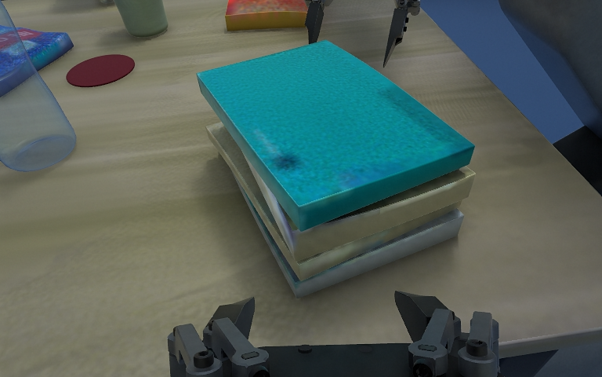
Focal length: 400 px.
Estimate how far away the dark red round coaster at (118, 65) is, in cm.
53.3
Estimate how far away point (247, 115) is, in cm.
29.1
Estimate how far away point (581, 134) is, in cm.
72.2
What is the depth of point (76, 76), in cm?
54.2
